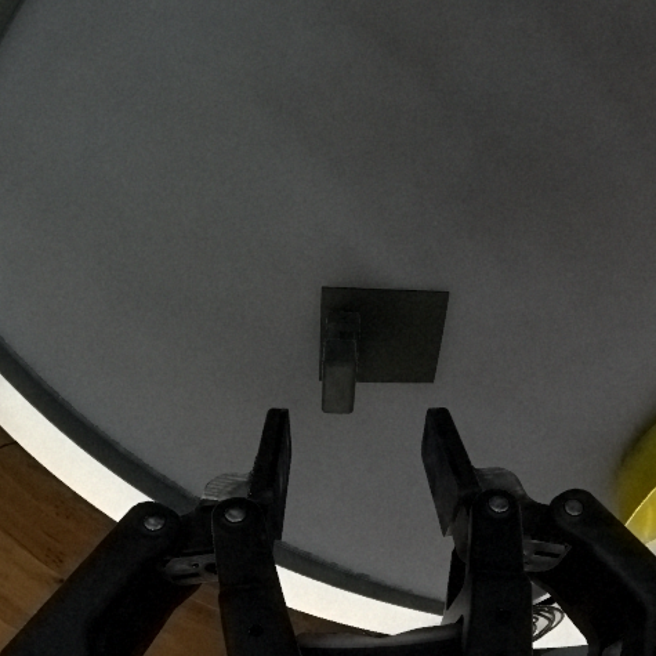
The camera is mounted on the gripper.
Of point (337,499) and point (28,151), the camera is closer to point (28,151).
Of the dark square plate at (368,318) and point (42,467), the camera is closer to the dark square plate at (368,318).
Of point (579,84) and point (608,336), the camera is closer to point (579,84).
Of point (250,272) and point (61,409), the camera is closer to point (250,272).
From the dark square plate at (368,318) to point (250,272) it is 69 mm.
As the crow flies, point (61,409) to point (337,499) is 238 mm.
